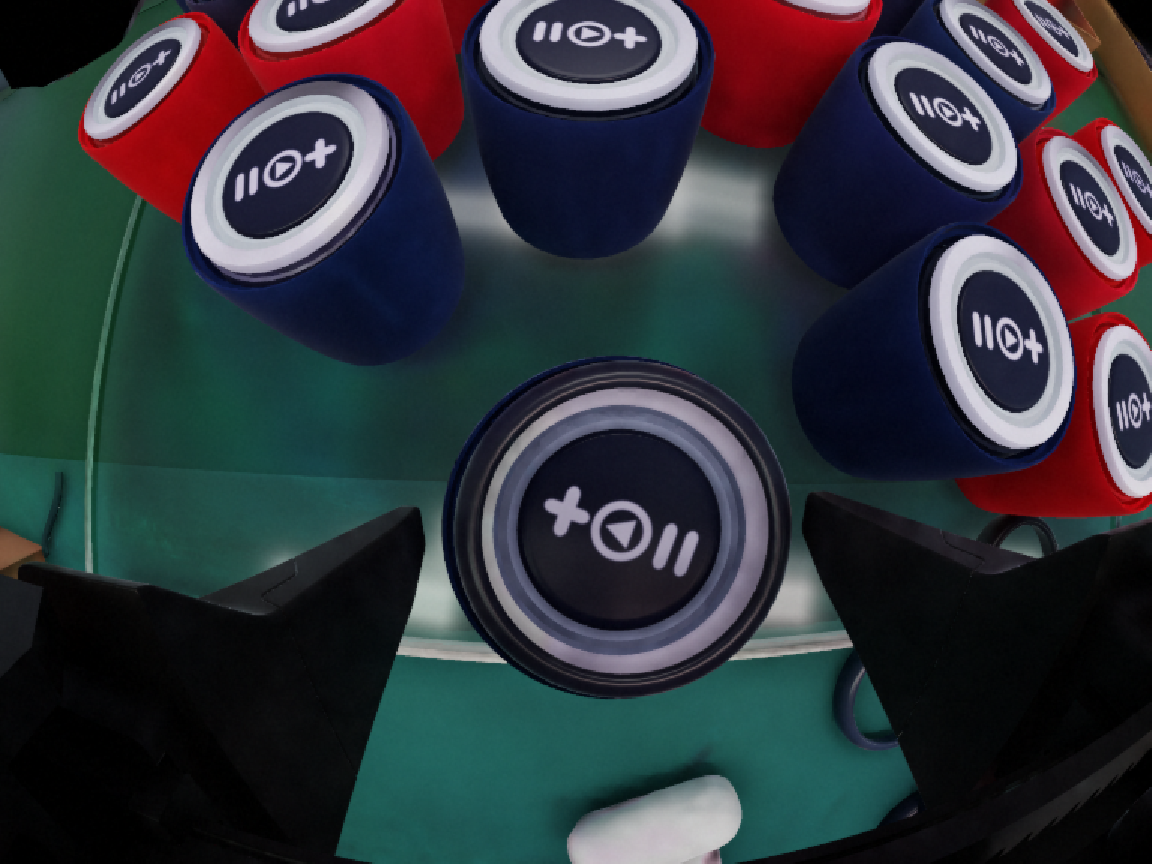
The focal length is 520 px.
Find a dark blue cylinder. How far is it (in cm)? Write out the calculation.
Position in the image: (618, 578)
Edge pixels: (481, 530), (767, 530)
Size in the image = 767 - 481 = 286 px
Physical size ≈ 6.6 cm
Depth = focal length * physical size / size in the image = 520 * 6.6 / 286 = 12.0 cm
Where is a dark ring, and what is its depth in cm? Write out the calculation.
Position in the image: (684, 383)
Edge pixels: (502, 649), (742, 409)
Size in the image = sqrt((742 - 502)^2 + (649 - 409)^2) = 339 px
Physical size ≈ 7.6 cm
Depth = focal length * physical size / size in the image = 520 * 7.6 / 339 = 11.7 cm
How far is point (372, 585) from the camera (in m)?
0.08
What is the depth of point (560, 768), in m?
0.23
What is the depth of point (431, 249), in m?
0.17
